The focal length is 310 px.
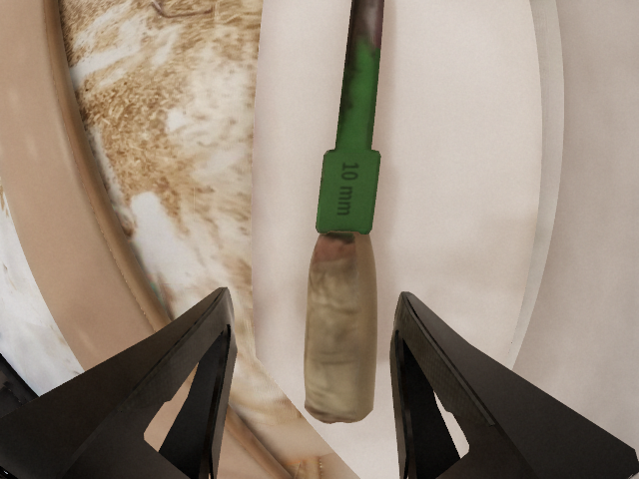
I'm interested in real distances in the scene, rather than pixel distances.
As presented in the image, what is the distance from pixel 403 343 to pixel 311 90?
101mm

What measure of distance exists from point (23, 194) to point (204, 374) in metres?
0.220

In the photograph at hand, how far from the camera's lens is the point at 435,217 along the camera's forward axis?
0.414 feet

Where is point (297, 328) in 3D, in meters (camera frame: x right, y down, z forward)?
(-0.011, 0.042, 0.143)

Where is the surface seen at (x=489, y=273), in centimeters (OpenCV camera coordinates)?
(7.9, 1.6, 13.0)

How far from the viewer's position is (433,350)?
6.1cm

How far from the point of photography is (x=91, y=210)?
157 mm

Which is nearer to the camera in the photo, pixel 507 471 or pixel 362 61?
pixel 507 471

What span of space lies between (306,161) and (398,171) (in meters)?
0.038

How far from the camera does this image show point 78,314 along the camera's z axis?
178 mm

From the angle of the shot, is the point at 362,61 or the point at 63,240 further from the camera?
the point at 63,240

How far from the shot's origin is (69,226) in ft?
0.530

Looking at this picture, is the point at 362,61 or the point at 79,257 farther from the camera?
the point at 79,257

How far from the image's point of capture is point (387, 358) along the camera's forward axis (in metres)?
0.144

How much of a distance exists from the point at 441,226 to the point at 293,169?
0.067m

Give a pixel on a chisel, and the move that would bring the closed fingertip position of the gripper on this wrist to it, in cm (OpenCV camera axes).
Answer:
(337, 381), offset (0.9, 3.1, 1.1)

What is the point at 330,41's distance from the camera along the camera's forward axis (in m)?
0.112

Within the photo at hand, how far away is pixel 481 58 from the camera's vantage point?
0.108 metres
